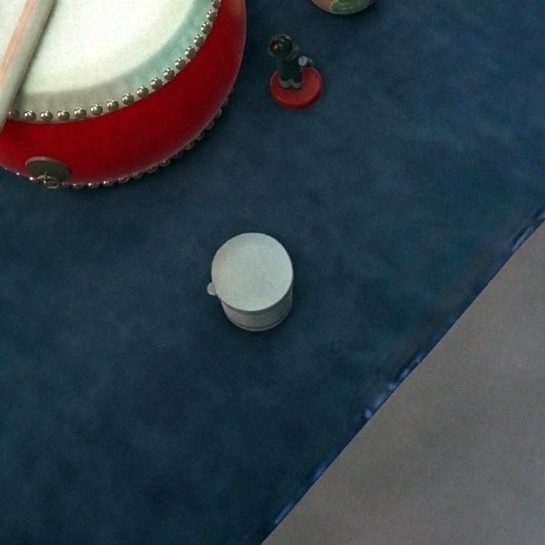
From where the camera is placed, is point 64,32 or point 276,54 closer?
point 64,32

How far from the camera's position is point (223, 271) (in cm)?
71.4

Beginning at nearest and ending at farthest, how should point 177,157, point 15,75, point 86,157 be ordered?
point 15,75 < point 86,157 < point 177,157

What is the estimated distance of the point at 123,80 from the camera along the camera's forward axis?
692 millimetres

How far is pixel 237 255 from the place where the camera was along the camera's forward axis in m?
0.719

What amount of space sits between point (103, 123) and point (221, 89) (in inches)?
3.79

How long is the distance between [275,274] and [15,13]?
25.0cm

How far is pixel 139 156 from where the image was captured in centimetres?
73.7

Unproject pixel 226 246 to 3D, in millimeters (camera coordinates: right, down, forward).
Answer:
(-31, -18, 722)

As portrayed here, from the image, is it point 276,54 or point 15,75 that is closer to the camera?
point 15,75

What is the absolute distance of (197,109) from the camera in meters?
0.737

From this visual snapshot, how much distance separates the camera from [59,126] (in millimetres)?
700

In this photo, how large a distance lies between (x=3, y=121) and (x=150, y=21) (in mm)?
120

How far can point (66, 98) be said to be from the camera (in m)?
0.691

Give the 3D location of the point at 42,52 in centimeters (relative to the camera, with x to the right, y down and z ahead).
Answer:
(-15.2, -14.6, 69.8)

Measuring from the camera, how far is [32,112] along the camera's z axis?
69.6 centimetres

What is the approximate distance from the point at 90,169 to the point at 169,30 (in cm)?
11.2
